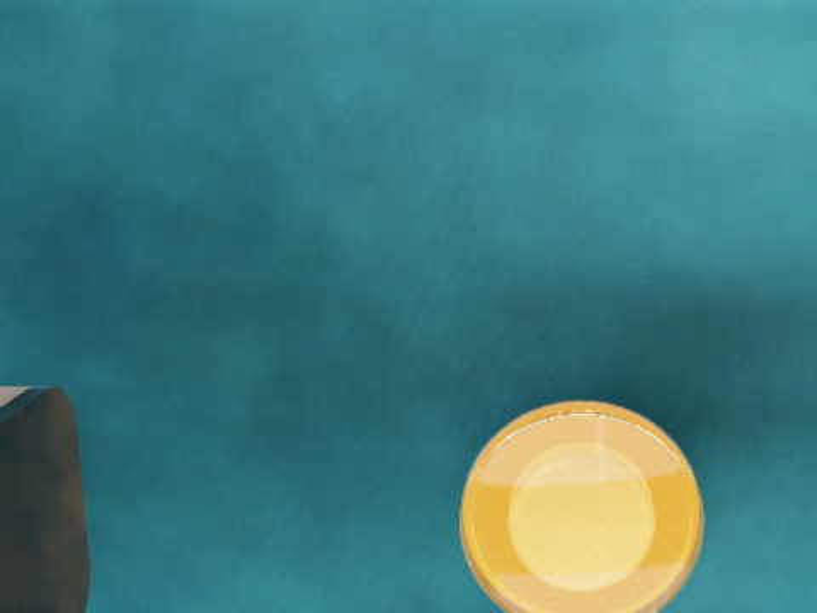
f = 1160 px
> Along the approach axis only, how far from the fingertips to point x=181, y=486? Answer in millimetres. Tell me briefly.
Looks like 39 mm.
> Sideways, where's point x=596, y=60 compared to the fingertips? Answer in millimetres. Tell me briefly.
Roughly 3 mm to the right.
> Tell me whether the hand should shift up or down, as the wrist camera sees it, to point at point x=125, y=552. Tell me briefly.
Down, in the camera frame.
> How far must I translate sideways so my jaws align with point x=125, y=552? Answer in millimetres. Tell me briefly.
About 57 mm to the left, I think.
> Please state the horizontal and vertical adjustment that aligns the gripper's axis with point x=181, y=486. Answer in millimetres. Answer in a sentence.
Slide 49 mm to the left and 17 mm down.
> remaining fingertip advance to point x=125, y=552? Answer in millimetres. Tell me briefly.
39 mm in the pointing direction.
